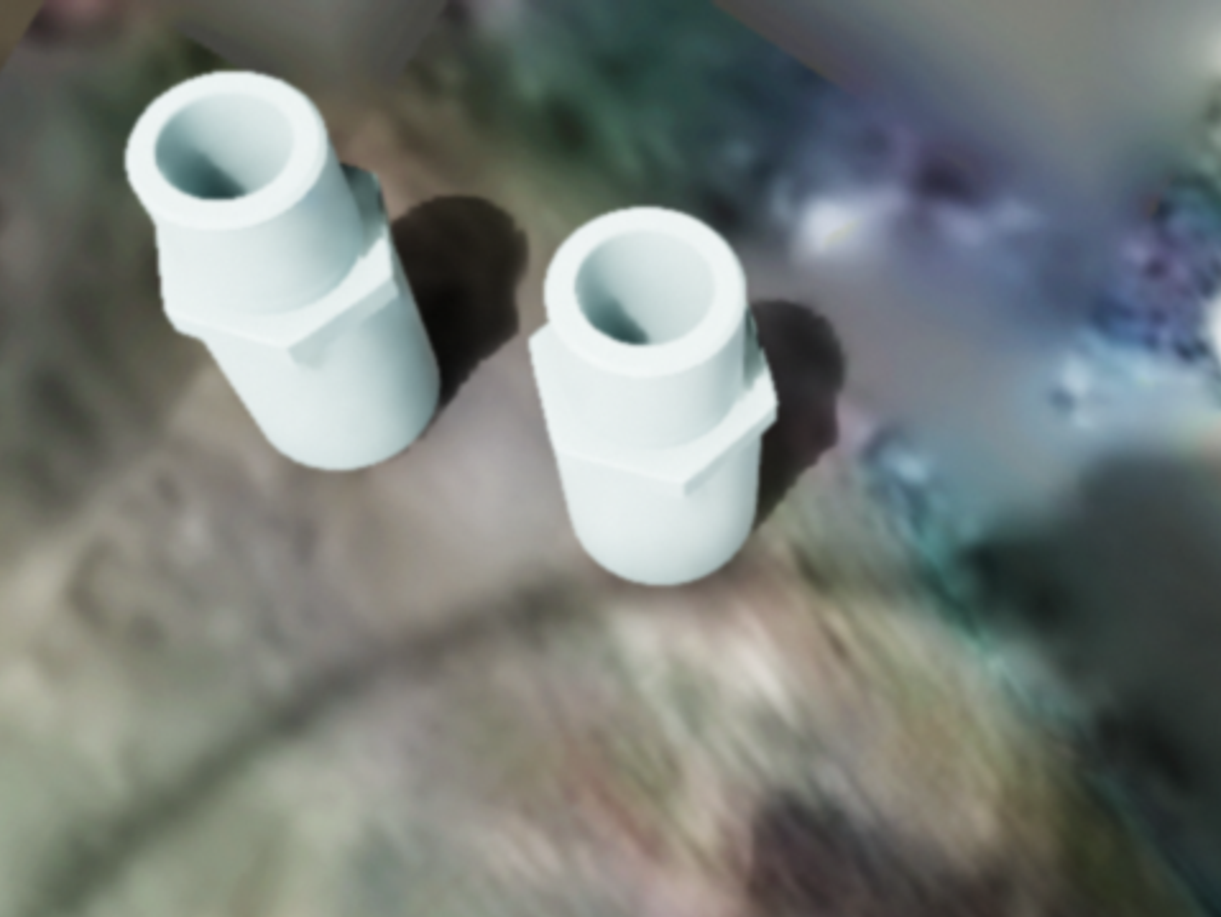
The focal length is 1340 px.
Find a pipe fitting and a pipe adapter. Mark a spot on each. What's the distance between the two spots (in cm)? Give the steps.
Pipe fitting: at (341, 351), depth ≈ 19.4 cm
Pipe adapter: at (642, 318), depth ≈ 18.9 cm
Offset in the image plane ≈ 4.4 cm
Depth offset = 19.4 - 18.9 = 0.5 cm
Distance = √(offset in the image plane² + depth offset²) = √(4.4² + 0.5²) = 4.4 cm
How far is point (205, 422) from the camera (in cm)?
22.6
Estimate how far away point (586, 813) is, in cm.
20.5
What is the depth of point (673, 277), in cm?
17.9
